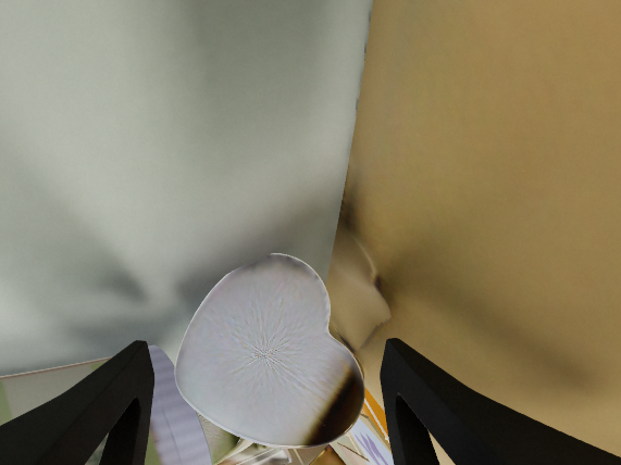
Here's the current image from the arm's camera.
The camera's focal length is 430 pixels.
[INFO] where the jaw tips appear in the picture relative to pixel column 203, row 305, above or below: Below.
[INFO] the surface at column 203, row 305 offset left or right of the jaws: Left: 17mm.
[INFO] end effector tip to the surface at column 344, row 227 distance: 43mm.
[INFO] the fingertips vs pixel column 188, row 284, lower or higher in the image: Lower.
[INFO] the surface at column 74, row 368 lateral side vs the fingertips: Left.
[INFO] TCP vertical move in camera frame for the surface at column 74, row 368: Down.
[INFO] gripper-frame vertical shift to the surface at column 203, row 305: Up: 8mm.
